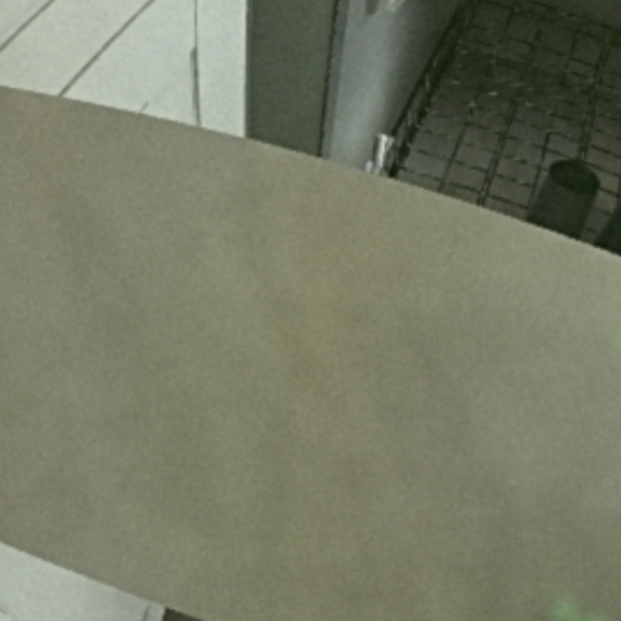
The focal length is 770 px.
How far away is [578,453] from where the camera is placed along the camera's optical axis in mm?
80

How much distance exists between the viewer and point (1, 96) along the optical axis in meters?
0.09

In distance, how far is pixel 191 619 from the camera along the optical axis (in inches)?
30.97

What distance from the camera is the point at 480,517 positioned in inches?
3.21

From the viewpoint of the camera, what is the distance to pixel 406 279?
84 mm

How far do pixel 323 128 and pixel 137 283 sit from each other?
52.9 centimetres

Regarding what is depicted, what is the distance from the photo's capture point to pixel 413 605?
8.2 cm

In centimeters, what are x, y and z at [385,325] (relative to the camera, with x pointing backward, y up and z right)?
(-8.4, -0.2, 0.8)

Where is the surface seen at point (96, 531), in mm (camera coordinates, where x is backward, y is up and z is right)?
(-89, -26, -27)

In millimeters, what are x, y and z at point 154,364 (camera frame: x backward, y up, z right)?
(-88, -6, -18)

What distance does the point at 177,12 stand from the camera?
37.6 cm

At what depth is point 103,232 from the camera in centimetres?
9.0

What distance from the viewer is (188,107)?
445 millimetres
